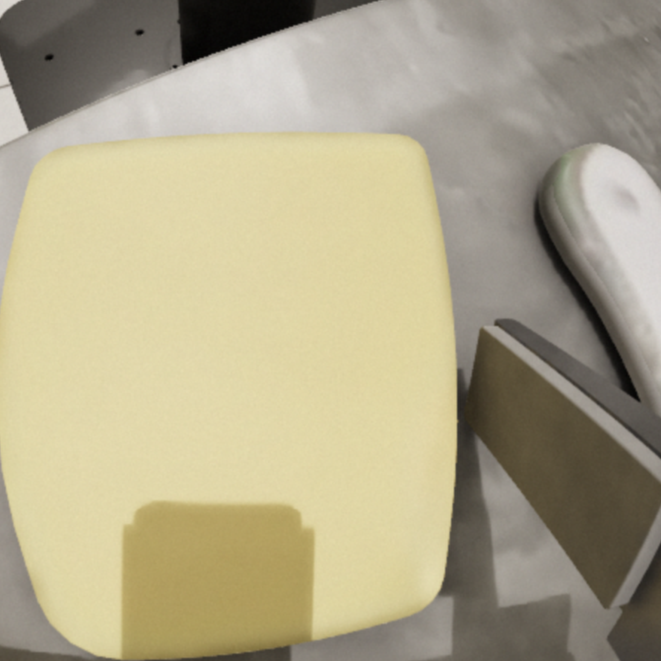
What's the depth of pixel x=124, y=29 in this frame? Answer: approximately 62.1 cm
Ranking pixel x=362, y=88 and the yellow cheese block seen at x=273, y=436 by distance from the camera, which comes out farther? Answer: pixel x=362, y=88
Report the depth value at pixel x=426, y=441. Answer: approximately 8.7 cm
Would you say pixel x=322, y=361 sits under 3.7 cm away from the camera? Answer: no
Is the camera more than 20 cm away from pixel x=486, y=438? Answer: no
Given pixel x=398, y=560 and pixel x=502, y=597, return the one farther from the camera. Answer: pixel x=502, y=597
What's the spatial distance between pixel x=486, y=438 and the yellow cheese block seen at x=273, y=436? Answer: approximately 3.5 cm
